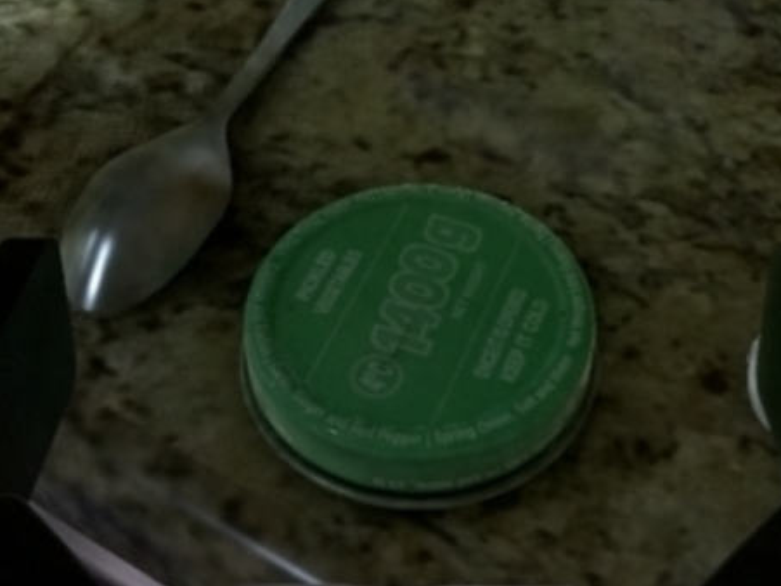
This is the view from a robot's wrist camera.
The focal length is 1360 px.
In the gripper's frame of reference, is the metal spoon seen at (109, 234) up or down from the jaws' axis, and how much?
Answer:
down 1.9 inches
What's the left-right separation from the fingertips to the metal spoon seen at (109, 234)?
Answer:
left 2.6 inches
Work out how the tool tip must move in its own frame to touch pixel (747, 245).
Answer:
right 2.9 inches; down 2.3 inches; forward 4.4 inches
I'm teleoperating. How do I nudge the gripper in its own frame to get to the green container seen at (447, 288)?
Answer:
right 0.3 inches; down 2.0 inches; forward 3.2 inches
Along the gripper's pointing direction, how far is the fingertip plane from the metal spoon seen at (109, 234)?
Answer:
4.0 inches
